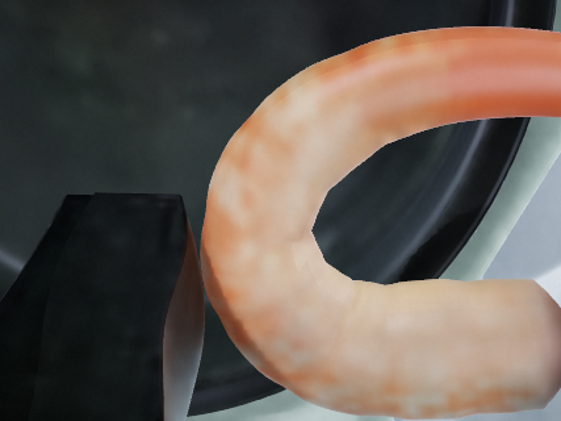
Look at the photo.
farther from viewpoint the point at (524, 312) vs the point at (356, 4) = point at (356, 4)
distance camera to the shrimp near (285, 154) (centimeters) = 7.6
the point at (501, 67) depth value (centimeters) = 7.1
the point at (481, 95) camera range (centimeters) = 7.3
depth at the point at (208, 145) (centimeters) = 16.9
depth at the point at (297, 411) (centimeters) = 17.0
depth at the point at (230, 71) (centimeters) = 16.4
